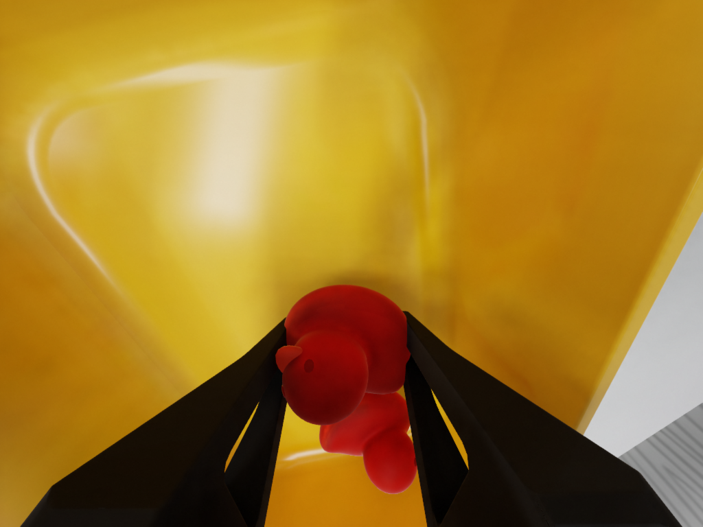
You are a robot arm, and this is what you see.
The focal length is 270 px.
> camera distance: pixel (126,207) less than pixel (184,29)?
no
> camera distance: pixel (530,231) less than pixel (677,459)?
yes
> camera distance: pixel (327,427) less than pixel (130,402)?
no
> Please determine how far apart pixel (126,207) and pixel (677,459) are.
48.4 centimeters
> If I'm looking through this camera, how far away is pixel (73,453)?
8.8 centimeters
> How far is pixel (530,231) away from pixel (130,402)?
15.6 centimeters
